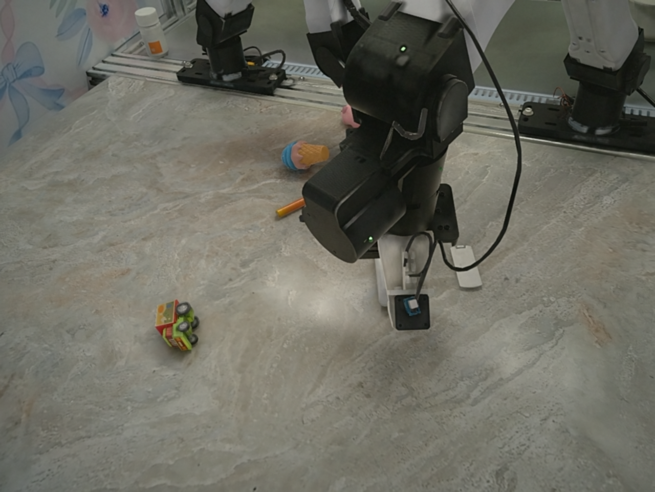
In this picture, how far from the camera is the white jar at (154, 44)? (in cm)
105.8
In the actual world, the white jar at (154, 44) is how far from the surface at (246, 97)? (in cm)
26.8
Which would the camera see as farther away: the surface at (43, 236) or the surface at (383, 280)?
surface at (43, 236)
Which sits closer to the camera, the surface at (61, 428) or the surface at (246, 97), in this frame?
surface at (61, 428)
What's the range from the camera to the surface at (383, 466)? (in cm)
46.0
